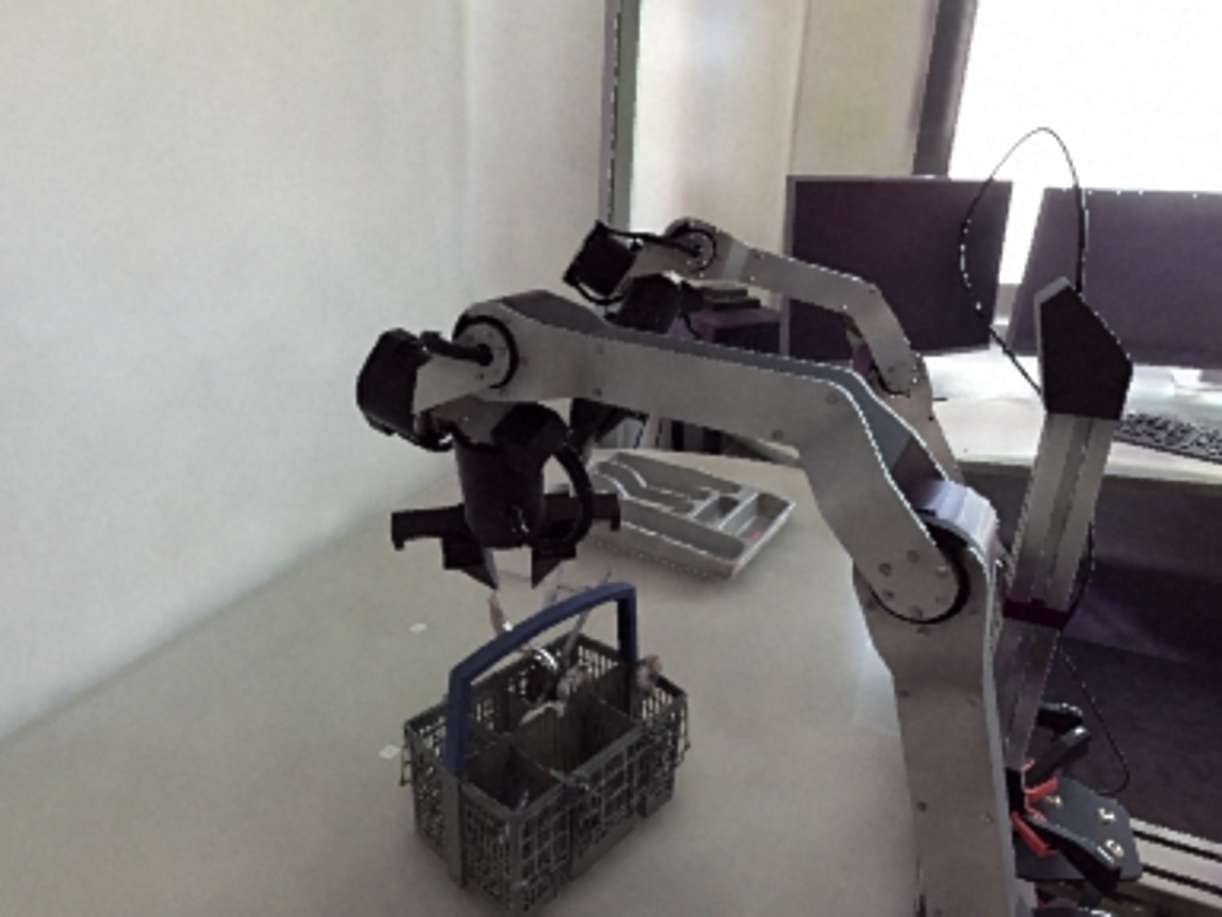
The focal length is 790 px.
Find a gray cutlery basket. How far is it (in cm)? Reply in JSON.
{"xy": [485, 762], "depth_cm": 65.9}
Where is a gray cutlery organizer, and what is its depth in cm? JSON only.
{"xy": [657, 501], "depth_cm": 142.2}
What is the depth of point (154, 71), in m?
0.874
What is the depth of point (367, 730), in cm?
85.3
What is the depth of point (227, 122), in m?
0.970
